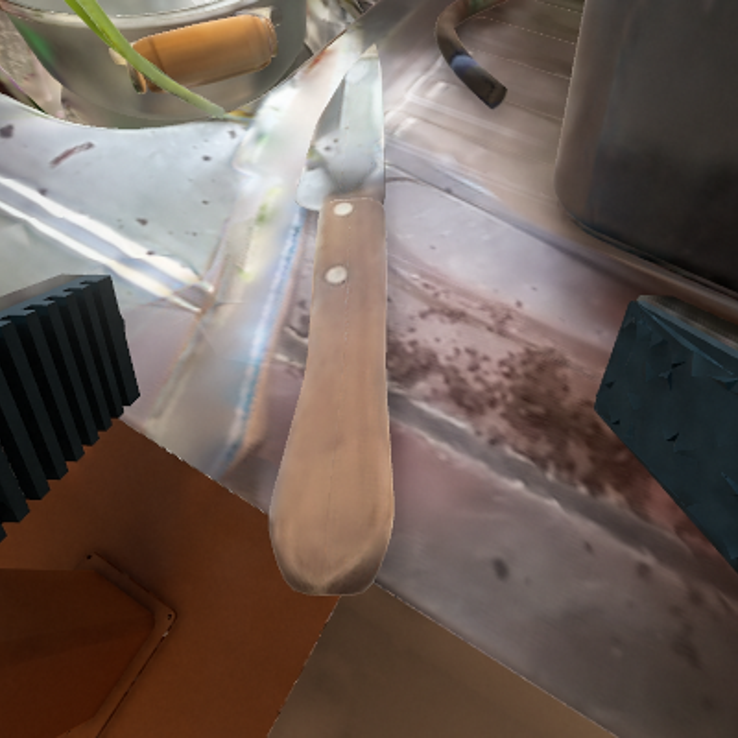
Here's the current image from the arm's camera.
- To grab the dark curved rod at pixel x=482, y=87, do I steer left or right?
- right
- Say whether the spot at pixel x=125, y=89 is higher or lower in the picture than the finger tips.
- higher
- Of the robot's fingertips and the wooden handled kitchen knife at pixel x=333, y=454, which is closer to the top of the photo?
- the robot's fingertips
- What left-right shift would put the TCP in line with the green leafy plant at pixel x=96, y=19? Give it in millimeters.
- 95 millimeters to the left
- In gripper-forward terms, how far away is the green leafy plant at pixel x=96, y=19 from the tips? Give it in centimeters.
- 11.4 centimeters
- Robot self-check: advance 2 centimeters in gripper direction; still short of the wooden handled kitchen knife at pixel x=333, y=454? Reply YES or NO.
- NO
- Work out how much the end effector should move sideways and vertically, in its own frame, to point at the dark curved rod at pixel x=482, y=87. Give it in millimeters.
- 52 millimeters to the right, 59 millimeters up
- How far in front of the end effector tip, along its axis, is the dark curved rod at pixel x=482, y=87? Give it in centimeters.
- 15.9 centimeters
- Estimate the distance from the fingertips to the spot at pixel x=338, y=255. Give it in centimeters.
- 6.4 centimeters
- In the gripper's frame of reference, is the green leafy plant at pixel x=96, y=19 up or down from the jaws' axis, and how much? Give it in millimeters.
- 74 millimeters up
